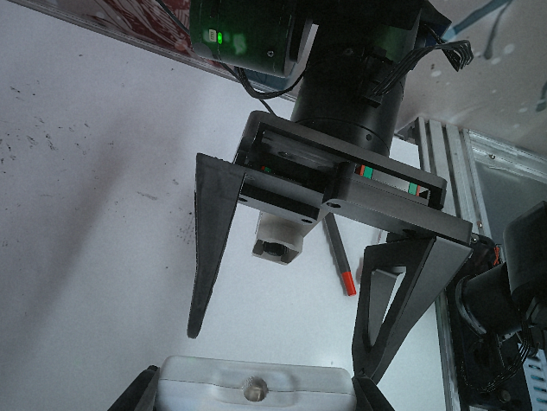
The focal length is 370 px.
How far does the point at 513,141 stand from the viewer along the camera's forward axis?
2.024ft

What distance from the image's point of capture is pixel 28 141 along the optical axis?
1.212 feet

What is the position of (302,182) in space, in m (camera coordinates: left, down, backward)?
(-0.016, -0.013, -0.207)

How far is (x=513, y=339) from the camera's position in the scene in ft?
1.309

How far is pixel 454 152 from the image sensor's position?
567 mm

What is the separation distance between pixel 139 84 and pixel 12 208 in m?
0.210

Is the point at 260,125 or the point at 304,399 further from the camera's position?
the point at 260,125

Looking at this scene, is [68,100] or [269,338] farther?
[68,100]

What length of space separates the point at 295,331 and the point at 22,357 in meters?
0.225

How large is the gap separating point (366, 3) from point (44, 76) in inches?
15.79

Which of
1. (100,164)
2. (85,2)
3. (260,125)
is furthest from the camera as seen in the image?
(85,2)

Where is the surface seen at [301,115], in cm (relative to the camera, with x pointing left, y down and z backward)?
(-1.4, -4.6, -18.7)

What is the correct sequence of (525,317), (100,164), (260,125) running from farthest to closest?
(100,164) > (525,317) > (260,125)

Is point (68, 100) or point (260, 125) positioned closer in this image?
point (260, 125)

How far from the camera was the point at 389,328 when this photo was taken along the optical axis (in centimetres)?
17.2

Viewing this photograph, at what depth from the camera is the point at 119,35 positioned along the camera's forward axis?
0.554 meters

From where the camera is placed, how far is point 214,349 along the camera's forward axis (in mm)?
320

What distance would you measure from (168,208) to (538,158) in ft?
2.033

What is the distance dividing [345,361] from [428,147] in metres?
0.371

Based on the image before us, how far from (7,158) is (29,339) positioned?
179mm

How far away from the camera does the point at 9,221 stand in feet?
1.062

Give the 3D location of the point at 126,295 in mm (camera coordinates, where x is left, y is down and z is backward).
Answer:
(130, 79, -321)

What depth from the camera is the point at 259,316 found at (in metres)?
0.347
